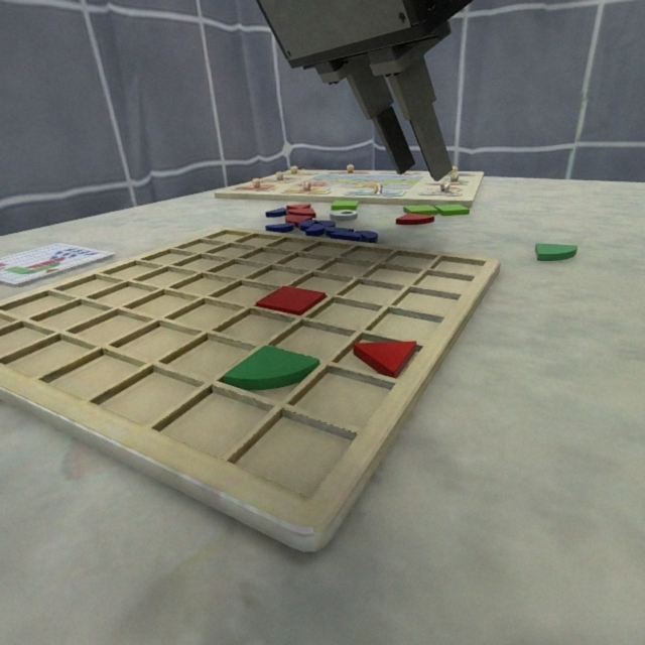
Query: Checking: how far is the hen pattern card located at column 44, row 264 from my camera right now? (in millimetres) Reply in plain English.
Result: Its depth is about 302 mm.
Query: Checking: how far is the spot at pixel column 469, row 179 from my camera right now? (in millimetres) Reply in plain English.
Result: Its depth is about 551 mm.
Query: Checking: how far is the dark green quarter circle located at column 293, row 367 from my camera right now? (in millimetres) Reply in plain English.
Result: Its depth is about 157 mm.
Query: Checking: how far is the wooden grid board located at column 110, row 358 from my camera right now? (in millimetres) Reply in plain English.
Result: Its depth is about 178 mm.
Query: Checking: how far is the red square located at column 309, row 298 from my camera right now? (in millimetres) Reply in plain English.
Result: Its depth is about 214 mm.
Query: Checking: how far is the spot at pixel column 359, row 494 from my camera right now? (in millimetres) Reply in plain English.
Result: Its depth is about 114 mm.
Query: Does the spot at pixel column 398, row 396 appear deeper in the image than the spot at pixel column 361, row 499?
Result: yes
